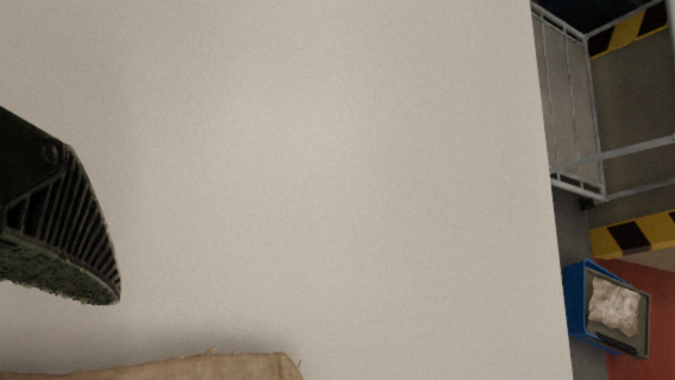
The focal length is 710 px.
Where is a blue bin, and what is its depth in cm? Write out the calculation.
Position in the image: (597, 302)
Edges: (605, 351), (607, 270)
Size in the image = sqrt((607 - 605)^2 + (351 - 270)^2) = 81 px
Physical size: about 23.0 cm
Depth = focal length * physical size / size in the image = 710 * 23.0 / 81 = 201.6 cm
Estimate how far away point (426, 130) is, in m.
0.400
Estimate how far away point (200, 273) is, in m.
0.285
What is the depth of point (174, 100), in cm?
29.3
